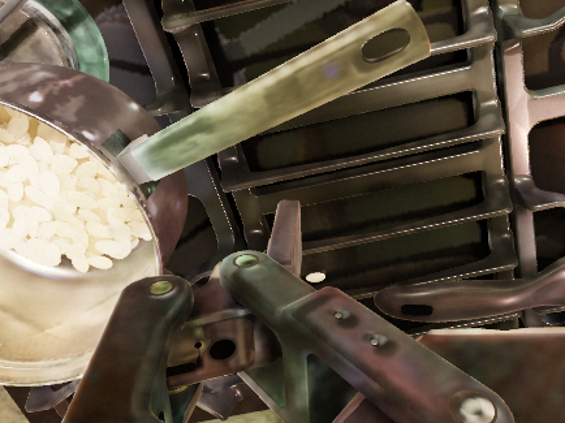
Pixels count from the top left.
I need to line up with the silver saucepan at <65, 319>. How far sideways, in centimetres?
left by 21.4
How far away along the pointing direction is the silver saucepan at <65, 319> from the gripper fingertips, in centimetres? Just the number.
13.2
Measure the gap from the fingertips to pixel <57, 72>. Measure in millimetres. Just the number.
239
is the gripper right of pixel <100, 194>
yes
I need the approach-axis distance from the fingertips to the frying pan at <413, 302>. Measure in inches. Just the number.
4.6
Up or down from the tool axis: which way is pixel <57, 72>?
up
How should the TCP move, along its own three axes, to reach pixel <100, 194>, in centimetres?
left by 19.3, down by 6.6, forward by 16.8
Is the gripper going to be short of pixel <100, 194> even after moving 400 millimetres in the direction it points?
no
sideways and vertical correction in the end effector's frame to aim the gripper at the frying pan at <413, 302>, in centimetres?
right by 1.6, down by 12.2
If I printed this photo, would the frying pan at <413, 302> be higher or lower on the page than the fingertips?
lower
